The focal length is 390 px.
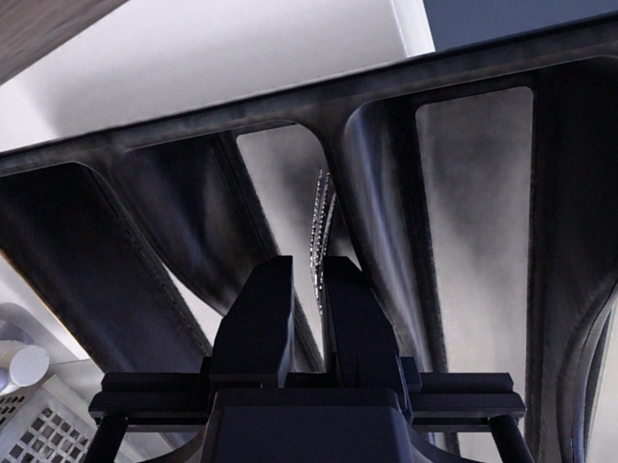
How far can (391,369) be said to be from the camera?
0.282ft

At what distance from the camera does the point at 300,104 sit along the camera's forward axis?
3.11 inches

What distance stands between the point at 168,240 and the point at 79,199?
0.064m

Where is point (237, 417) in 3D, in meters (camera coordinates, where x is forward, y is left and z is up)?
(0.054, 0.010, -0.026)

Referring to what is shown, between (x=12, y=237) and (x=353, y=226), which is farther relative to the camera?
(x=12, y=237)

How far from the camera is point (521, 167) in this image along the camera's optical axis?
117mm

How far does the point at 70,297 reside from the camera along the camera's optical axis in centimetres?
14.8

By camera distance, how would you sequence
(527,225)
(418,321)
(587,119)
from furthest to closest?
1. (418,321)
2. (527,225)
3. (587,119)

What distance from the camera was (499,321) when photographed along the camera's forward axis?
152 mm

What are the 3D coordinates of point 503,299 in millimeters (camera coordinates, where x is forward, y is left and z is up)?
(146, -73, -26)

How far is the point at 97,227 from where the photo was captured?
6.32 inches

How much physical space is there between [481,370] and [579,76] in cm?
12.6

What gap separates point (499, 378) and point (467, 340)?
0.236ft

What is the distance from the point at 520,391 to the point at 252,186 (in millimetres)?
148

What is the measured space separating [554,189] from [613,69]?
47 mm

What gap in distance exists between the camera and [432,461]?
0.210 feet

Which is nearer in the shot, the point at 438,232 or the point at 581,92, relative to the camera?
the point at 581,92

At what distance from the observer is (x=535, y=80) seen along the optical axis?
0.104 meters

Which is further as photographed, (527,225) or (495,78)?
(527,225)

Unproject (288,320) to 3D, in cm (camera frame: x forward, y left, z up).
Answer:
(9.7, 0.5, -2.2)

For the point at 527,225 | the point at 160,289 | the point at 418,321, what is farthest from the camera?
the point at 160,289

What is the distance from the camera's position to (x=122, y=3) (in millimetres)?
118

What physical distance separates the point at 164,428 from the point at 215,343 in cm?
2.4
